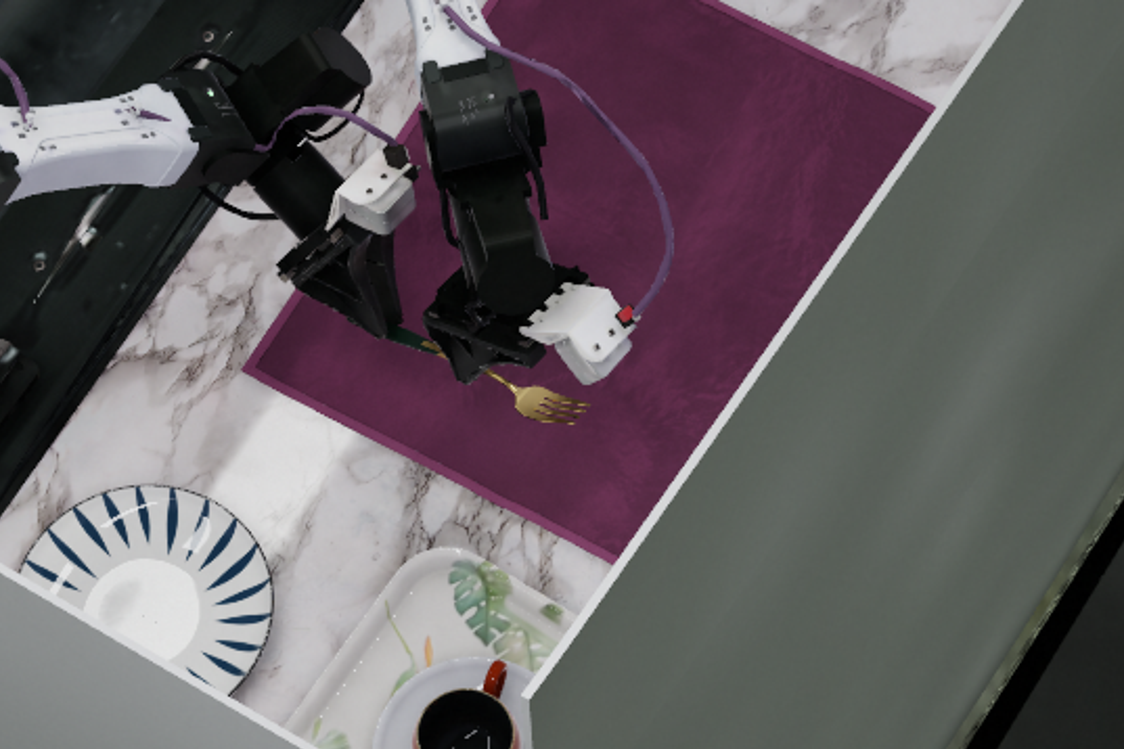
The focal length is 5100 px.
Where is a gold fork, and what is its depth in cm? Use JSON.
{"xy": [530, 398], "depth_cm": 388.0}
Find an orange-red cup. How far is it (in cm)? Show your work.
Position in the image: (484, 739)
Endpoints: (412, 744), (516, 725)
Size in pixels = sqrt((516 - 412)^2 + (744 - 725)^2) = 106 px
Physical size ≈ 8.0 cm
Depth = focal length * physical size / size in pixels = 5100 * 8.0 / 106 = 384.9 cm
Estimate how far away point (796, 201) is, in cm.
409.2
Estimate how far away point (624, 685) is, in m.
2.81
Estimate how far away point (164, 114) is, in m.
3.76
